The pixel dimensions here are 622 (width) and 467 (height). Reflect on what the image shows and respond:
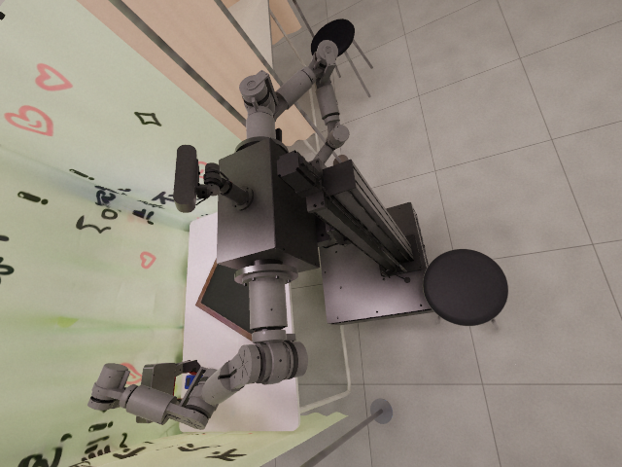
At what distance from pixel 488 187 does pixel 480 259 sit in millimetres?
705

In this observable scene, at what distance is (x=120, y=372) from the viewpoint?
2.858 feet

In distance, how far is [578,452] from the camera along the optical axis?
1.282m

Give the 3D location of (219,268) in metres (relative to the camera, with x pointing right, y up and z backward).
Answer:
(-0.444, -0.167, -1.488)

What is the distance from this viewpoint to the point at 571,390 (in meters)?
1.347

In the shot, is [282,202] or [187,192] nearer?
[187,192]

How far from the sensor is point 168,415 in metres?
0.857

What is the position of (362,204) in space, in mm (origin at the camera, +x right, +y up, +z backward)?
(139, 76, -820)

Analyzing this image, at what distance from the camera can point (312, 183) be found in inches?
28.81

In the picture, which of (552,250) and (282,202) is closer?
(282,202)

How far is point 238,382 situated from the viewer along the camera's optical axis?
70.8 centimetres

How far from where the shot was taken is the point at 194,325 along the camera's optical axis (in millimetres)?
1466

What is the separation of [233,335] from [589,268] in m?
1.670

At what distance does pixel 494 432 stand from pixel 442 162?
56.80 inches

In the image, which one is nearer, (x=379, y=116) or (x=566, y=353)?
(x=566, y=353)

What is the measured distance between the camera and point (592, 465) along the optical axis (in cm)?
125.4

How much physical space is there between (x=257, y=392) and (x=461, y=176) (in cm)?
159.6
